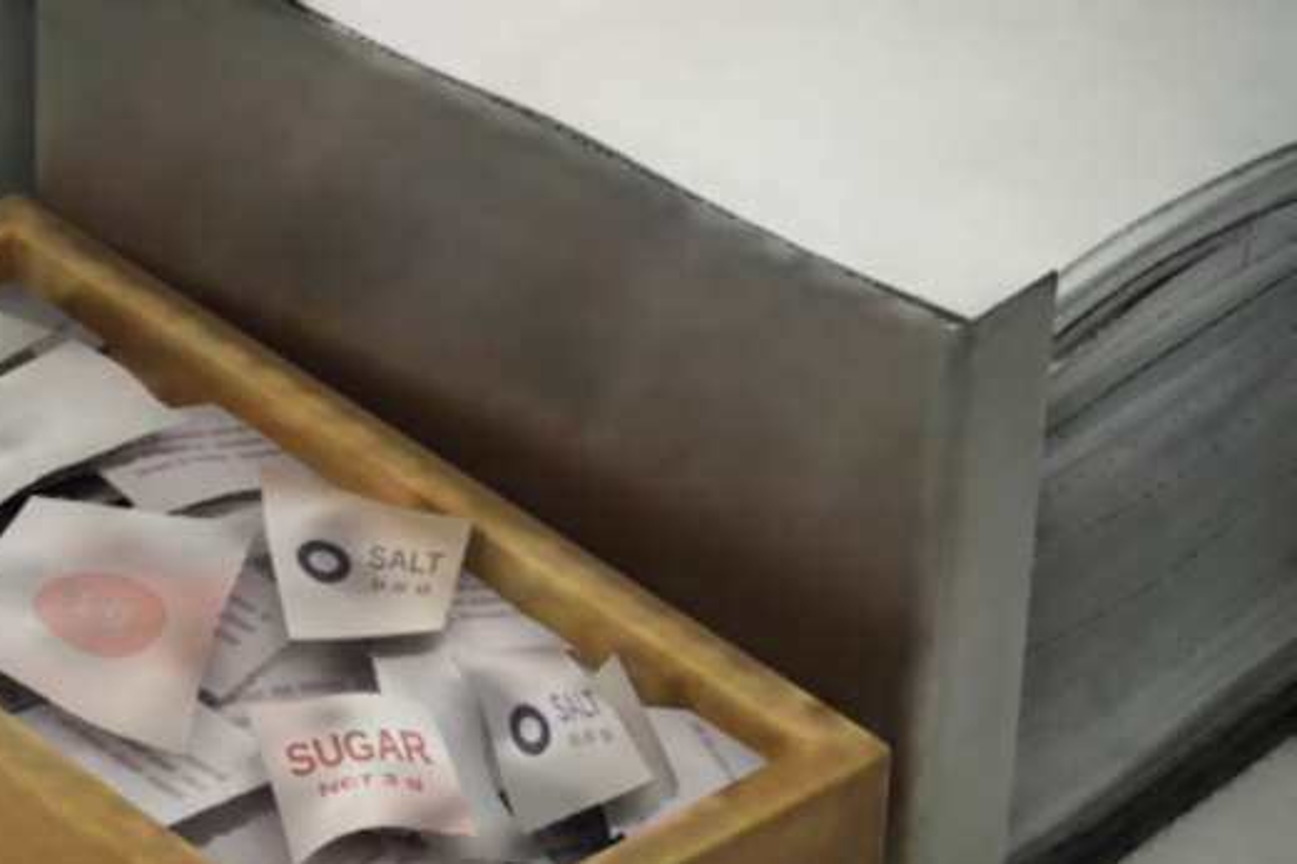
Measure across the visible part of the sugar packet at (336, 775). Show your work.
True size ≈ 2.3 cm
Opposite edges: (271, 786), (450, 757)
Apparent size = sqrt((450 - 271)^2 + (786 - 757)^2) = 181 px
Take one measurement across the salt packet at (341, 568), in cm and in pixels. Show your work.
True size ≈ 2.6 cm
Opposite edges: (269, 549), (450, 597)
Apparent size = sqrt((450 - 269)^2 + (597 - 549)^2) = 187 px
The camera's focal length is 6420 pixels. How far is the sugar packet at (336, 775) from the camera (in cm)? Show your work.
Distance from the camera = focal length * true size / apparent size = 6420 * 2.3 / 181 = 81.6 cm
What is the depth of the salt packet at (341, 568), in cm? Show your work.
Distance from the camera = focal length * true size / apparent size = 6420 * 2.6 / 187 = 89.3 cm
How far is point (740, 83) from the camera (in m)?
0.861
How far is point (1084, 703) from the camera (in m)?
0.880
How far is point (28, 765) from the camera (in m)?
0.802
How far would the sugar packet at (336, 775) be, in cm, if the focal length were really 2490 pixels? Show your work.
Distance from the camera = focal length * true size / apparent size = 2490 * 2.3 / 181 = 31.6 cm
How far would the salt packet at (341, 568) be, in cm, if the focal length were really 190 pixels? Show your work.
Distance from the camera = focal length * true size / apparent size = 190 * 2.6 / 187 = 2.6 cm
